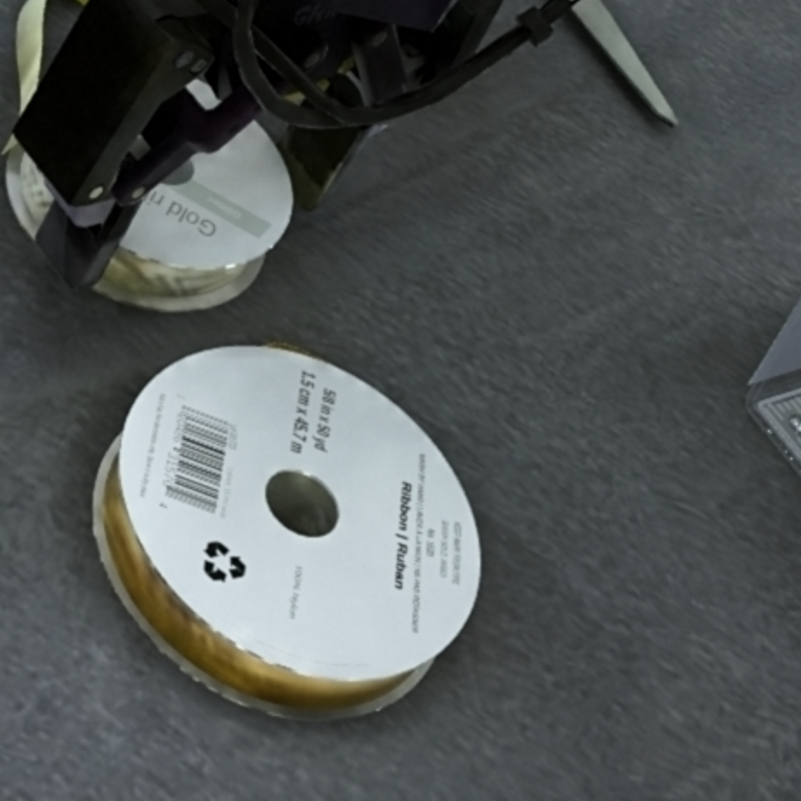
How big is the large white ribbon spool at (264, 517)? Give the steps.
Actual size ≈ 9.7 cm
Edges: (130, 409), (434, 655)
Size in the image = √((434 - 130)² + (655 - 409)²) = 391 px
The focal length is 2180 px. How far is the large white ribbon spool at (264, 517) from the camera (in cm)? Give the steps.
Depth = focal length × actual size / size in the image = 2180 × 9.7 / 391 = 54.1 cm
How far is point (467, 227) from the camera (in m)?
0.695
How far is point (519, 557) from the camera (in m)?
0.601
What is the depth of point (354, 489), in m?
0.567
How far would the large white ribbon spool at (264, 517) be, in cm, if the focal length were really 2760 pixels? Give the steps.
Depth = focal length × actual size / size in the image = 2760 × 9.7 / 391 = 68.5 cm
